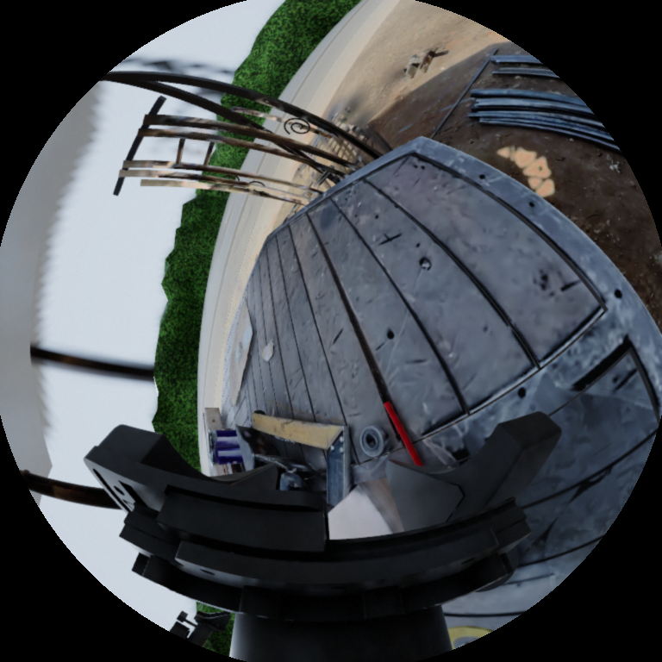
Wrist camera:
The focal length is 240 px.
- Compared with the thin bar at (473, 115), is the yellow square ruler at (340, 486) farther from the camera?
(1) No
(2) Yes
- (1)
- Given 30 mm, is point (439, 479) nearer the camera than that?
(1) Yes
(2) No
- (2)
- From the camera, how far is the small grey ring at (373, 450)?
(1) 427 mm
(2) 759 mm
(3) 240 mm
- (3)
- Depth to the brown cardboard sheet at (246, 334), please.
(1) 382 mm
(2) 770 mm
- (2)
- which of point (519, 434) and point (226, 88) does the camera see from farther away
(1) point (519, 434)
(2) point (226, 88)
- (2)
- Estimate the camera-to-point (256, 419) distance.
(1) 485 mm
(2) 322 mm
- (1)
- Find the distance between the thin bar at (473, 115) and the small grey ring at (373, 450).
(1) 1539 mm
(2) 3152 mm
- (1)
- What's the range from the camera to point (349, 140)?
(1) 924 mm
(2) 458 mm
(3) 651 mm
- (1)
